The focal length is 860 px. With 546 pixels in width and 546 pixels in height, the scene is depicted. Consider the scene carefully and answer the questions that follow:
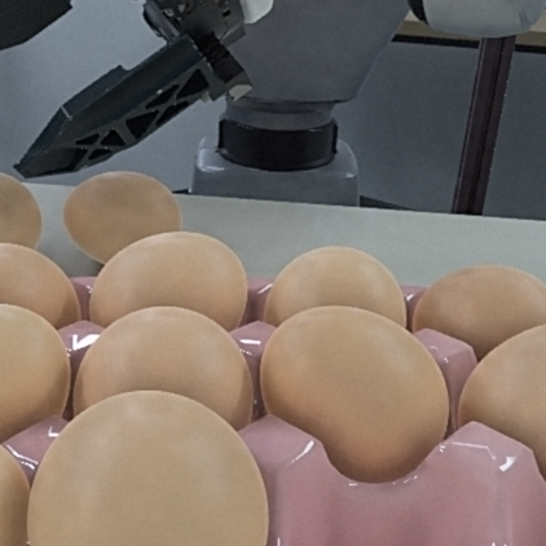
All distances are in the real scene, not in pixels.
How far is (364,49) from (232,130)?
0.124 meters

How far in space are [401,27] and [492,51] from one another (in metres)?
0.522

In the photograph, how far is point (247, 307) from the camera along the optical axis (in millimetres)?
263

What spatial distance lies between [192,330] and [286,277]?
0.057m

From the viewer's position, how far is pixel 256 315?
263 millimetres

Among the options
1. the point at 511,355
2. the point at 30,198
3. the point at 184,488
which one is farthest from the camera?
the point at 30,198

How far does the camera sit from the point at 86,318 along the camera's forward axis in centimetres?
26.0

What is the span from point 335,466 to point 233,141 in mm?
491

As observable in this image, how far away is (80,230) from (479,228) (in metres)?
0.221

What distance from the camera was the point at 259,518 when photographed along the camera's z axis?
0.147m

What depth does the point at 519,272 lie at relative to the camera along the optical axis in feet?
0.834

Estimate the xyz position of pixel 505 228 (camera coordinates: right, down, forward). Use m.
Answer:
(0.127, -0.024, 0.472)

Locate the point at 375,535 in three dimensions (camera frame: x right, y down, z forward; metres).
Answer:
(0.023, 0.059, 0.192)

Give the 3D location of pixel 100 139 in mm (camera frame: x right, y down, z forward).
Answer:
(-61, -47, 304)

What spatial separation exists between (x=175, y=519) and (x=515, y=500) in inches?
3.33

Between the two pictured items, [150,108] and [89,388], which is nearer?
[89,388]

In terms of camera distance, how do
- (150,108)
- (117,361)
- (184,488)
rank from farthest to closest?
1. (150,108)
2. (117,361)
3. (184,488)

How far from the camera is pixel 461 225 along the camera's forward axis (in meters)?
0.470

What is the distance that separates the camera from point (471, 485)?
18.3 cm

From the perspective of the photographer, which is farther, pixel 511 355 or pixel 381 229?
pixel 381 229

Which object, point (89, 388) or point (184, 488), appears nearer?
point (184, 488)

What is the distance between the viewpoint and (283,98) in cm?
61.6

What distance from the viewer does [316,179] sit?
0.654m
